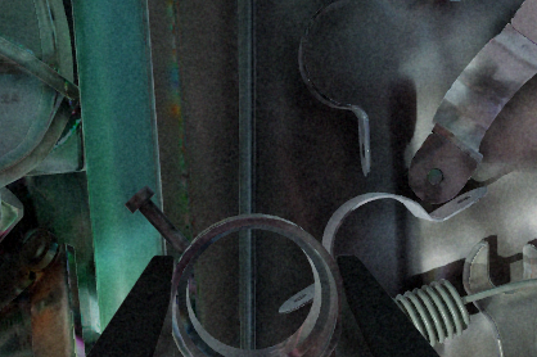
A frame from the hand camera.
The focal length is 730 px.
hand lateral shift for the coil spring (millimeters; count right as positive): +67
the rusty brown strip left-right offset relative to the gripper (millimeters; use signs: + is right): -55
L/R offset from the gripper to the thin metal rod at x=247, y=12 (millimeters; positive means right): +4
approach-axis distance from fingertips to the coil spring (millimeters): 54
the thin metal rod at x=247, y=12 forward offset from the jaw tips along the approach axis (millimeters): 117
